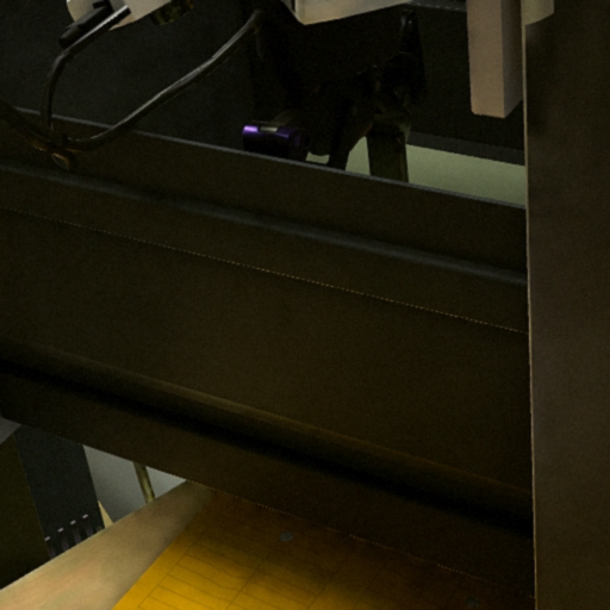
[INFO] the surface at (444, 526) farther than the surface at (583, 303) by: 0.161 meters
[INFO] the surface at (516, 156) farther than the surface at (259, 279) by: 0.258 meters
[INFO] the surface at (106, 259) farther than the surface at (591, 54) by: 0.258 meters
